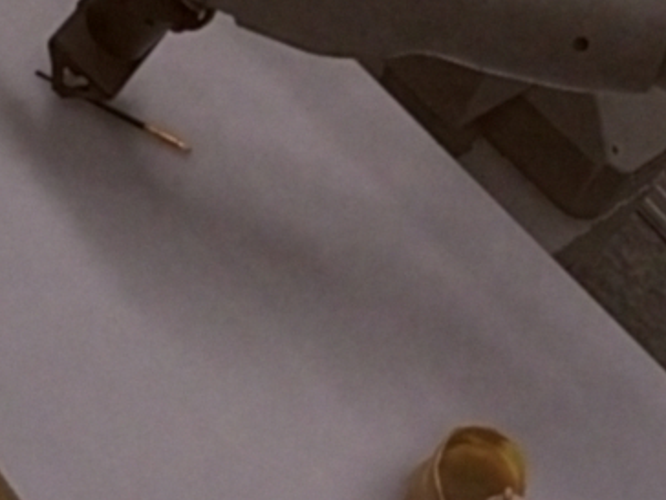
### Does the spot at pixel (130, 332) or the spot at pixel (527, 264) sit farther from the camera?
the spot at pixel (527, 264)

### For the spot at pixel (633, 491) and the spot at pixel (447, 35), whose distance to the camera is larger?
the spot at pixel (633, 491)

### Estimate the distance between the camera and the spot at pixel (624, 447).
0.839 meters

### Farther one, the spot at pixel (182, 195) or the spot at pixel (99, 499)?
the spot at pixel (182, 195)

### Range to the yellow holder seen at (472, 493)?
0.776 meters

